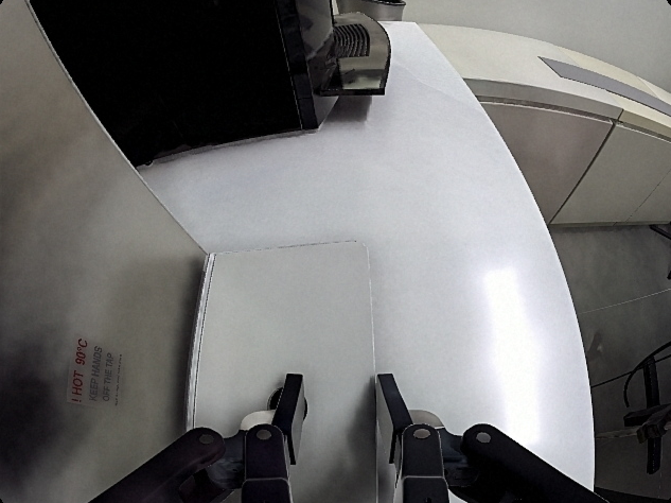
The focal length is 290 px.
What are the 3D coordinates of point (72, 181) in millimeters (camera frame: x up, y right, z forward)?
(25, -94, 69)

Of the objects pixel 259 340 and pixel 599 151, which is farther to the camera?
pixel 599 151

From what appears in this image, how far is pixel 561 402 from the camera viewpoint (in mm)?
116

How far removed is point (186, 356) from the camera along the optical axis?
0.137 meters

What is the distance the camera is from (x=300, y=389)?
0.105m

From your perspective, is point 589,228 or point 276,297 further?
point 589,228

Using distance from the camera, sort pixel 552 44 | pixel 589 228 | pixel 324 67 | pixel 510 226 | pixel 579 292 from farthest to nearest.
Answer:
pixel 589 228 > pixel 579 292 > pixel 552 44 > pixel 324 67 > pixel 510 226

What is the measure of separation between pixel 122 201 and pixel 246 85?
155mm

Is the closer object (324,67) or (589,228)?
(324,67)

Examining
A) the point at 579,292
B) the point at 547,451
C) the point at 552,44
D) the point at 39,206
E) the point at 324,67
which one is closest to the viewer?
the point at 39,206

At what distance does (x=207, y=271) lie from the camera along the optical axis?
6.27 inches

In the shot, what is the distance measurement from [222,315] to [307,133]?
0.183m

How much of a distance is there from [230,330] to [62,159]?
0.113m

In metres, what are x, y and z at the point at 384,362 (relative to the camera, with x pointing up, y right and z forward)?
(-0.060, 0.027, 0.147)

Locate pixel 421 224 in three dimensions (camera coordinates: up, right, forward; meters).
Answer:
(0.018, 0.058, 0.188)

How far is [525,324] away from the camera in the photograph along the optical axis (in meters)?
0.145

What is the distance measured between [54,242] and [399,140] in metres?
0.244

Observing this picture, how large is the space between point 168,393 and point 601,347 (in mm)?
1435

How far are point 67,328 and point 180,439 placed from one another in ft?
0.177

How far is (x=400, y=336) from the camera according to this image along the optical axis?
15.3cm

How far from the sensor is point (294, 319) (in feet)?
0.457

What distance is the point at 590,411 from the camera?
0.107 metres

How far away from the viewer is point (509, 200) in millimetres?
190
